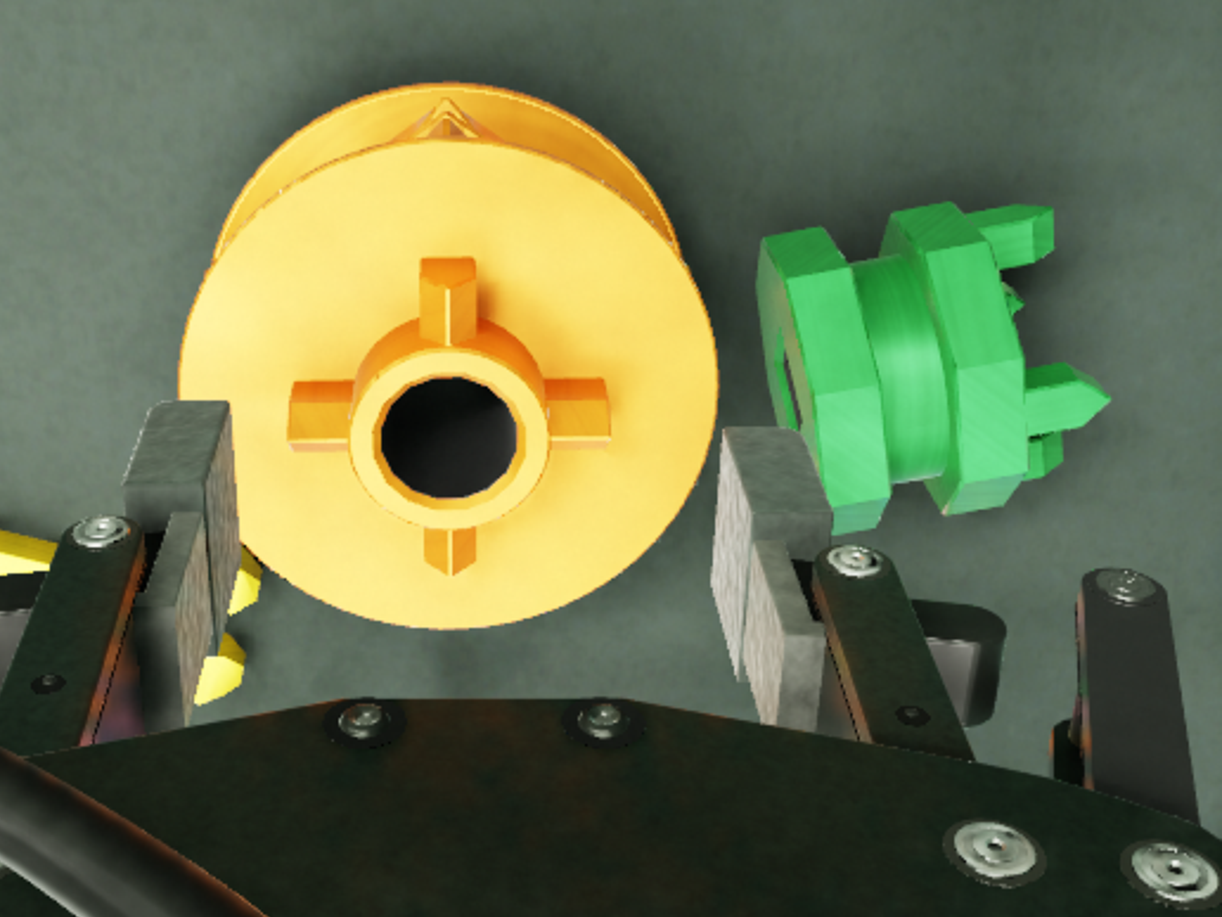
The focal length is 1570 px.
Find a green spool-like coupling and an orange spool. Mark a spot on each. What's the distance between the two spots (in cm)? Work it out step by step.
Green spool-like coupling: pixel (863, 377), depth ≈ 17.7 cm
Orange spool: pixel (387, 456), depth ≈ 17.1 cm
Offset across the image ≈ 5.4 cm
Depth offset = 17.7 - 17.1 = 0.6 cm
Straight-line distance = √(offset across the image² + depth offset²) = √(5.4² + 0.6²) = 5.4 cm
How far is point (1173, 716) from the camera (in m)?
0.113
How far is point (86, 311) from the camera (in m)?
0.210
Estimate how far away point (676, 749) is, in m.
0.101
